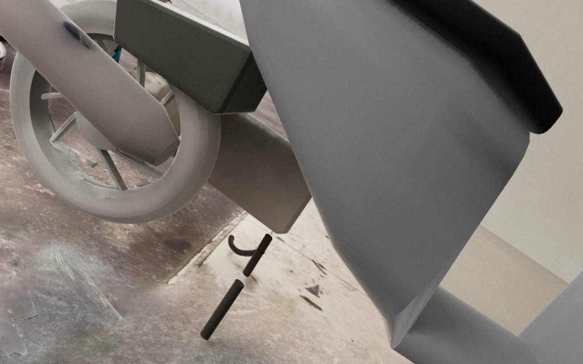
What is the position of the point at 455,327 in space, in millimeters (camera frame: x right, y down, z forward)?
(313, 278, 876)

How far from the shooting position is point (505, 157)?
2.367ft

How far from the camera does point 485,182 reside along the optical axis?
72.4 cm

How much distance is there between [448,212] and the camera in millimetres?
741

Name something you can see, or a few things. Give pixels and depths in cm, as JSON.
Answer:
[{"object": "grey vehicle", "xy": [400, 125], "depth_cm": 71.4}]

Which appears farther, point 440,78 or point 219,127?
point 219,127

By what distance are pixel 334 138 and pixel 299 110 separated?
7.4cm

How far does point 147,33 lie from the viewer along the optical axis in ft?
2.79

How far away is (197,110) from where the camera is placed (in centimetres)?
90.1

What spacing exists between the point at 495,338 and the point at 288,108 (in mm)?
632

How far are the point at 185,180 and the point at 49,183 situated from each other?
325 mm

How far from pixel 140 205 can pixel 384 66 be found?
1.942 ft

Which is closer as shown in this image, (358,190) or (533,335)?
(358,190)

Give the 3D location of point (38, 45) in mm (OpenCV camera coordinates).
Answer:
(-407, -221, 740)

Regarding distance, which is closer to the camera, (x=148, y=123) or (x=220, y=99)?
(x=148, y=123)

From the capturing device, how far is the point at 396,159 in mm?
724

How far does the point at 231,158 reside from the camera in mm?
1060

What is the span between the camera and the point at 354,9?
0.71 meters
